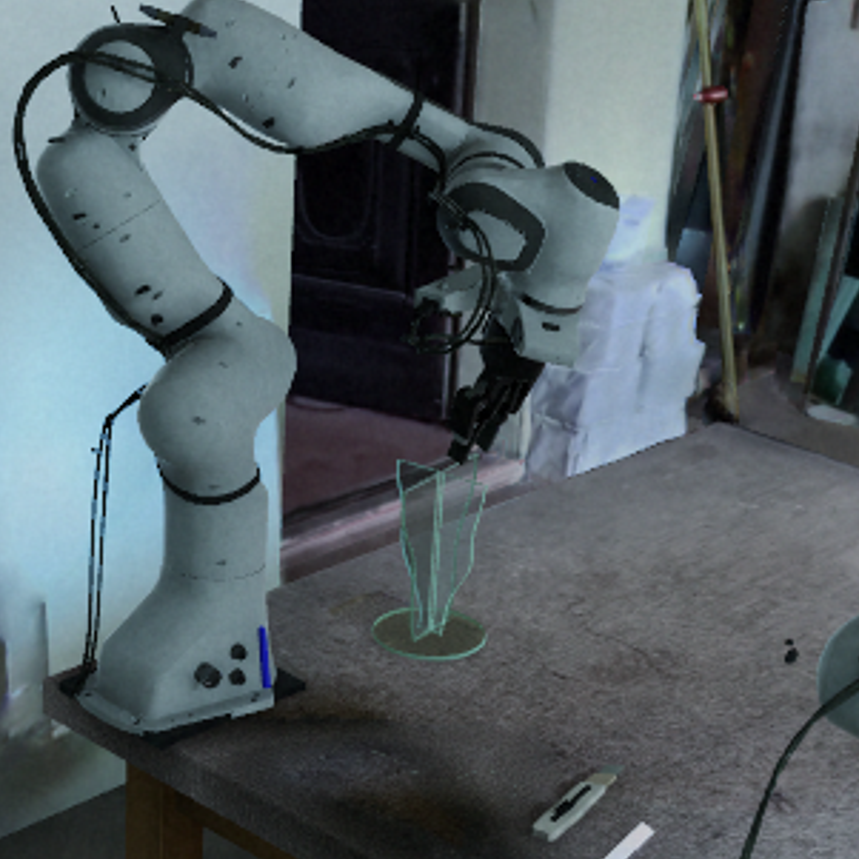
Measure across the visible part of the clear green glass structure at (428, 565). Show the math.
True size ≈ 21.5 cm
Endpoints: (427, 658), (431, 468)
Apparent size = sqrt((431 - 427)^2 + (658 - 468)^2) = 190 px
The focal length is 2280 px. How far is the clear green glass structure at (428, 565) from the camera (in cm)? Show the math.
Distance = focal length * true size / apparent size = 2280 * 21.5 / 190 = 258.0 cm
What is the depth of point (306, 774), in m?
2.31
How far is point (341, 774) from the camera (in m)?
2.31
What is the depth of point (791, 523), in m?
2.99
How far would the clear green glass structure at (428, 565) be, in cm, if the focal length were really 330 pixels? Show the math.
Distance = focal length * true size / apparent size = 330 * 21.5 / 190 = 37.3 cm
